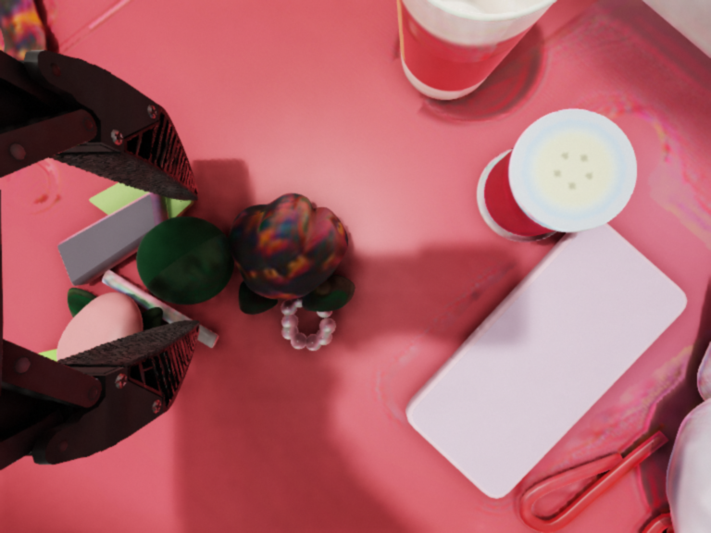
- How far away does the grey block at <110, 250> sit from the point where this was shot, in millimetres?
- Roughly 190 mm from the viewpoint.
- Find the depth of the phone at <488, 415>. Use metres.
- That's 0.186 m.
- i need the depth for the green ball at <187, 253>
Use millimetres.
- Depth: 161 mm.
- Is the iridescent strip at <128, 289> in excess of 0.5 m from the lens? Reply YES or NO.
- NO
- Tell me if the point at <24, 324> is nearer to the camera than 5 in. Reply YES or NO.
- NO
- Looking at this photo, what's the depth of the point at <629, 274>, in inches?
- 7.2 in or so.
